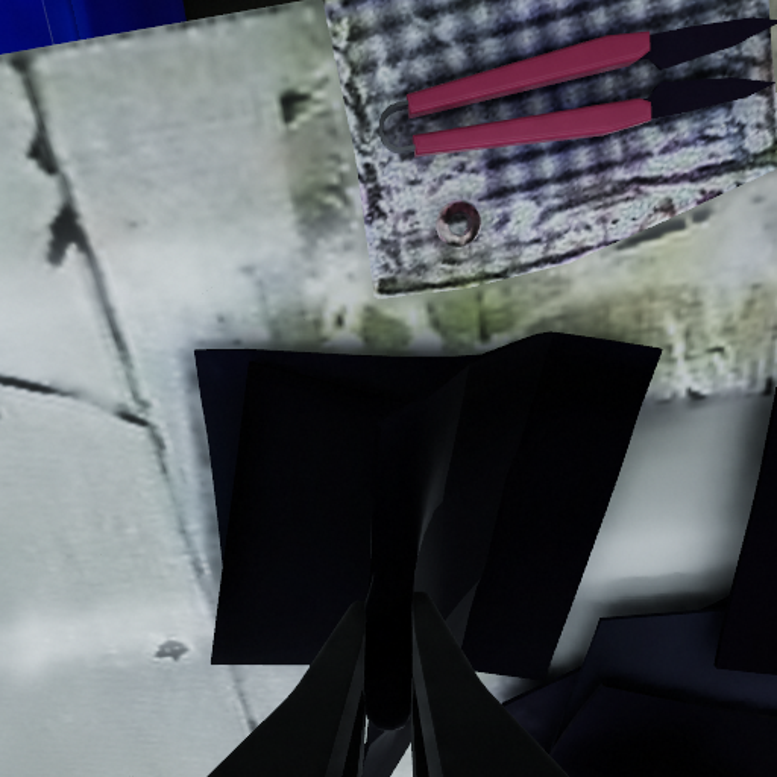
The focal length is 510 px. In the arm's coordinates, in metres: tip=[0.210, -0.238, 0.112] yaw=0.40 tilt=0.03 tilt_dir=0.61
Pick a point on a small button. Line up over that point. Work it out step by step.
Small button: at (466, 219)
Spot straight below the gripper: (388, 464)
Error right in the image: about 0.023 m
Error up in the image: about 0.078 m
Image right, in the arm's axes = (cos(yaw), sin(yaw)) = (cos(0.40), sin(0.40)) = (0.921, 0.389)
Image up, in the arm's axes = (-sin(yaw), cos(yaw)) = (-0.389, 0.921)
Move = error right * image right + error up * image up = 0.023 * (0.921, 0.389) + 0.078 * (-0.389, 0.921) = (-0.009, 0.081) m
Goal = tip + move = (0.210, -0.238) + (-0.009, 0.081) = (0.201, -0.157) m
Distance to move = sqrt((-0.009)^2 + 0.081^2) = 0.081 m
Lined up before moving (within 0.02 m)? 0.081 >= 0.02, so no
